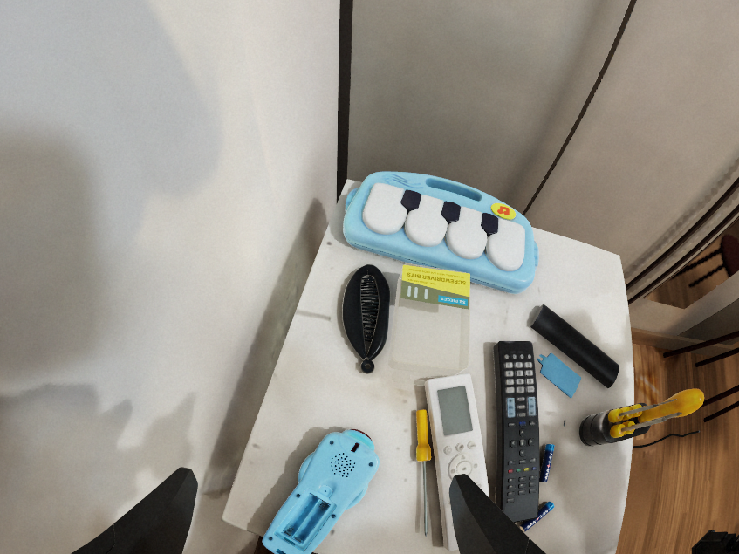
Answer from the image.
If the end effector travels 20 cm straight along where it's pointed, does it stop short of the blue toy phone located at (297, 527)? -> nope
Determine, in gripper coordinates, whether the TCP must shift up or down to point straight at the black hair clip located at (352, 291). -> In the end effector's frame, pointing straight at the black hair clip located at (352, 291) requires the gripper to move down.
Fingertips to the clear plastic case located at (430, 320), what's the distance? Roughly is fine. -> The clear plastic case is located 28 cm from the end effector's fingertips.
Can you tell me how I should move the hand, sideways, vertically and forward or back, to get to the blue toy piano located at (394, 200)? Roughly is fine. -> Reaching the blue toy piano means the fingers travel 7 cm to the right, 4 cm up and 38 cm forward.
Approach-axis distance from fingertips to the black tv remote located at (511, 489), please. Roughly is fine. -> To be level with the black tv remote located at (511, 489), the gripper must still advance 12 cm.
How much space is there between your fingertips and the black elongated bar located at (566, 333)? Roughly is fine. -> The black elongated bar located at (566, 333) sits 41 cm from the gripper's fingertips.
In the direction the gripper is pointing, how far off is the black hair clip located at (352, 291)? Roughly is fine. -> Moving straight along its axis, the tool tip reaches the level of the black hair clip after 30 cm.
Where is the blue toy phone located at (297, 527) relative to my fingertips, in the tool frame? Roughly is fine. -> In the end effector's own frame, reaching the blue toy phone located at (297, 527) takes a move of 4 cm to the left, 23 cm down and 10 cm forward.
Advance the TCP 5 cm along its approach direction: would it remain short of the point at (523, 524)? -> yep
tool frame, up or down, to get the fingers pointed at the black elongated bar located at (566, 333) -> In the gripper's own frame, pointing straight at the black elongated bar located at (566, 333) requires the gripper to move down.
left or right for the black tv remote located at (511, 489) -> To line up with the black tv remote located at (511, 489), the gripper must shift right.
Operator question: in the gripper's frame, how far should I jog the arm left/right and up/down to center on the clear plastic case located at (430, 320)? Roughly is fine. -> In the gripper's own frame, pointing the fingers straight at the clear plastic case located at (430, 320) calls for a shift of 10 cm to the right and 7 cm down.
